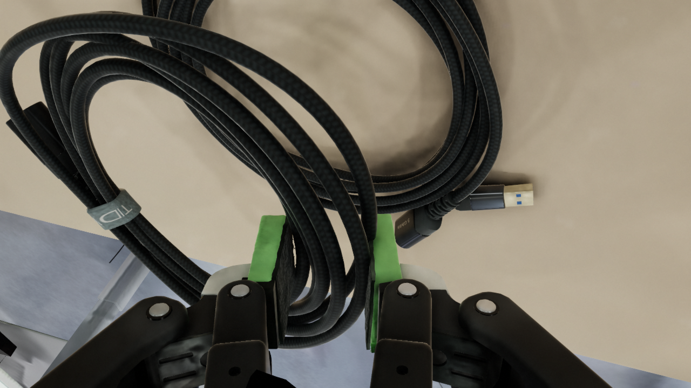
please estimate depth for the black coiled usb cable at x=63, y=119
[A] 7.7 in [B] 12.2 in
[A]
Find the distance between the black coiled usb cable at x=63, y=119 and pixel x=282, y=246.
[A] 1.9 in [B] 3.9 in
[B]
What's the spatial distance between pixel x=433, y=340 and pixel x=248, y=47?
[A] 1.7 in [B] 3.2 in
[B]
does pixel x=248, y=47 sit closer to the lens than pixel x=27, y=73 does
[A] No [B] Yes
[B]
